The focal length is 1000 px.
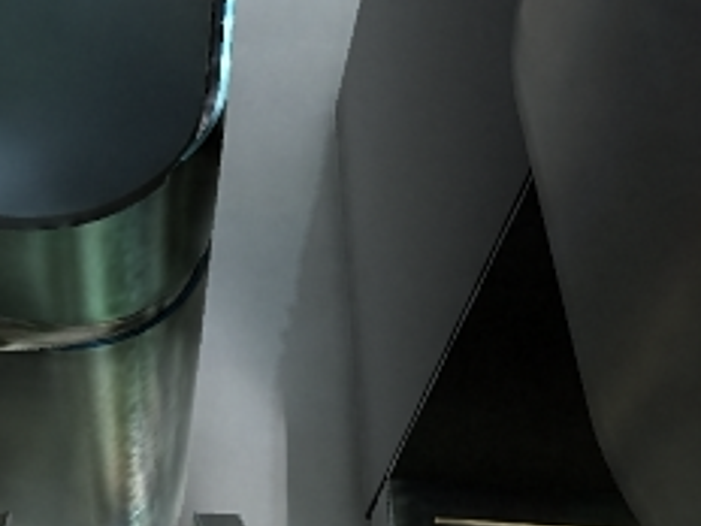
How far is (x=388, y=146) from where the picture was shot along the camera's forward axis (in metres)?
0.390

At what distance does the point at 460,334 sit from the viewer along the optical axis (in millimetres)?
291

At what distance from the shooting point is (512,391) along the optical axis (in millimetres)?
318

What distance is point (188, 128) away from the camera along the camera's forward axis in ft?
0.657

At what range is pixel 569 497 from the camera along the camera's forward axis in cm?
37.1

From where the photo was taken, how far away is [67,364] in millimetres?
234

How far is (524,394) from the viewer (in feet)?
1.048

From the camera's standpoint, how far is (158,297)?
228 mm

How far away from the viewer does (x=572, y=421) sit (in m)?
0.334

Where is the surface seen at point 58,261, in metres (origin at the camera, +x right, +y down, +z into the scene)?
(-0.061, 0.000, 0.200)
